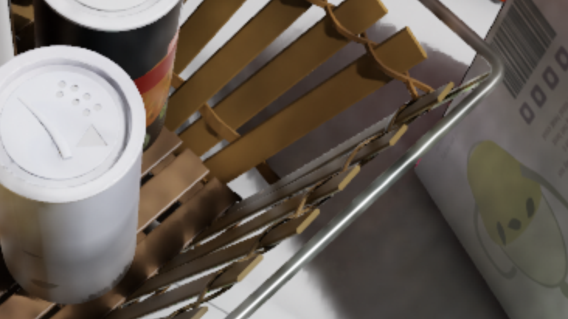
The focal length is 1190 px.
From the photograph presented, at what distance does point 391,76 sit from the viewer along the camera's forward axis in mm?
330

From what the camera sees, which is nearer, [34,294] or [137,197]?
[137,197]

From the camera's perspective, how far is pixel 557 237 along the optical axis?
351mm

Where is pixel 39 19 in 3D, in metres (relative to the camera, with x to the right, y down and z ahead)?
(-0.065, -0.038, 0.315)

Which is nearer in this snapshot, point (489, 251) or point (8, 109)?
point (8, 109)

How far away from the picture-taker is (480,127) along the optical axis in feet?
1.194

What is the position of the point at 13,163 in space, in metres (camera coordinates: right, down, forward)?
(-0.065, 0.001, 0.284)

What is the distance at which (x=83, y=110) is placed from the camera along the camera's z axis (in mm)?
291

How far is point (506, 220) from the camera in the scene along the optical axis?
374mm

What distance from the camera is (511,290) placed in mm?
391

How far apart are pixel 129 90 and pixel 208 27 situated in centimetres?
7.4

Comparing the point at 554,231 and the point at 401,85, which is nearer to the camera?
the point at 554,231

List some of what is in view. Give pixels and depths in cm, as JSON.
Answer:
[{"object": "cylindrical container", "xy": [56, 270], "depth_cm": 32.8}]

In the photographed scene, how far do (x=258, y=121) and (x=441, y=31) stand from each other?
0.081 m

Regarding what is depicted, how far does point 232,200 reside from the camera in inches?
14.95

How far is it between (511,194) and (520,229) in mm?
12

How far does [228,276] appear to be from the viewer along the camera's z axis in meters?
0.294

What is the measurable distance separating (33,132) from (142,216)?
0.301 ft
